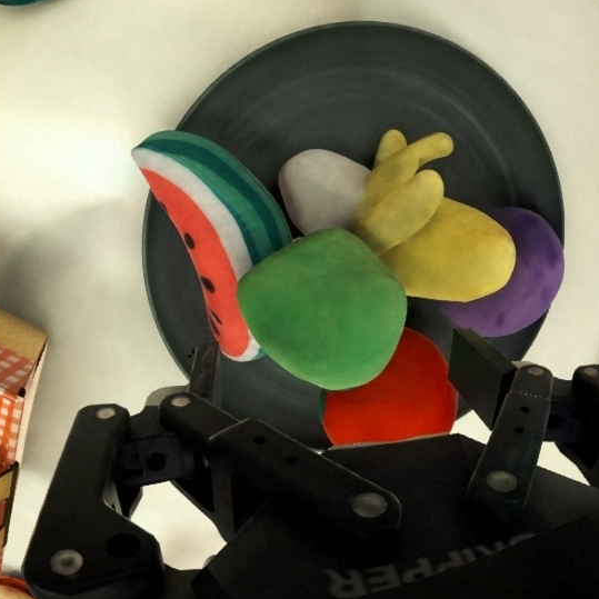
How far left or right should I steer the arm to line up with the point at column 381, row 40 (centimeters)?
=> right 3.9 cm
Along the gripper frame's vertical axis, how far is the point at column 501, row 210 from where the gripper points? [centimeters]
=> up 4.6 cm
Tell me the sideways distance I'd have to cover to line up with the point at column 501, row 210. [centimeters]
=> right 10.6 cm
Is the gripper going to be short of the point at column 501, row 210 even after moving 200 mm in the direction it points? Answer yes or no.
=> no
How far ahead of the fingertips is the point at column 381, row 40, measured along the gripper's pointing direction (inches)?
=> 3.2 in
